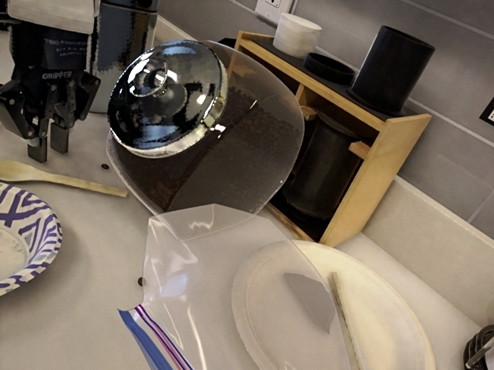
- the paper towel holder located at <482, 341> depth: 43.6 cm
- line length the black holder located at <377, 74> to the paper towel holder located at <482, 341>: 33.6 cm
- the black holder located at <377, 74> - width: 6.6 cm
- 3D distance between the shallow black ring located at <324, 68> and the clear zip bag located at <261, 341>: 33.7 cm
